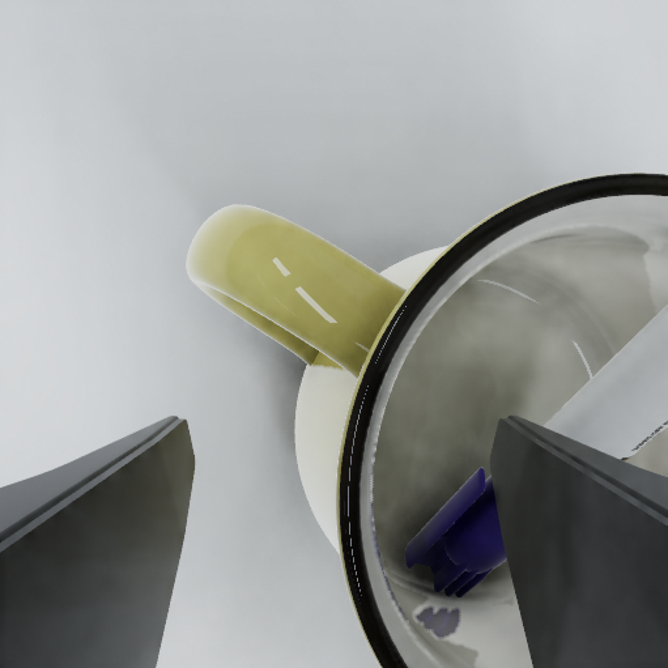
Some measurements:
The actual distance between point [611, 341] and point [63, 195] is close to 13.9 cm.
The actual distance between point [284, 306] and point [269, 186] is close to 8.2 cm.
The actual distance between point [215, 188] and point [69, 599] is close to 13.6 cm.
The camera is separated from point [215, 188] by 19.2 cm.
Comparing point [284, 306] with point [69, 599], the nearer to the camera is point [69, 599].
From where the picture was taken, point [269, 186] is about 19.4 cm away.
Along the camera's viewing axis, point [186, 96] is 19.0 cm out.
The distance from the camera to point [63, 195] is 18.5 cm.
